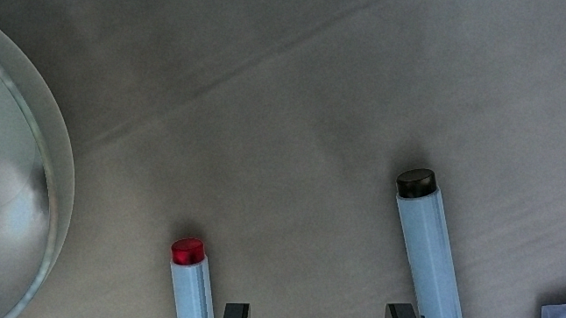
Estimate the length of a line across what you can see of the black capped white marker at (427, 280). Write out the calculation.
Physical span: about 1.4 cm
Edges: (413, 283), (454, 275)
Span in the image = sqrt((454 - 413)^2 + (283 - 275)^2) = 42 px
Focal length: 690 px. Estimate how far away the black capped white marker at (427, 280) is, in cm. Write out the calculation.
Distance = focal length * physical span / span in the image = 690 * 1.4 / 42 = 23.0 cm
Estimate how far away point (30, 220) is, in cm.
24.4
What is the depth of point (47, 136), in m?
0.19
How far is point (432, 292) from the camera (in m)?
0.24
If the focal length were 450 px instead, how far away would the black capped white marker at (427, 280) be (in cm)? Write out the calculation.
Distance = focal length * physical span / span in the image = 450 * 1.4 / 42 = 15.0 cm
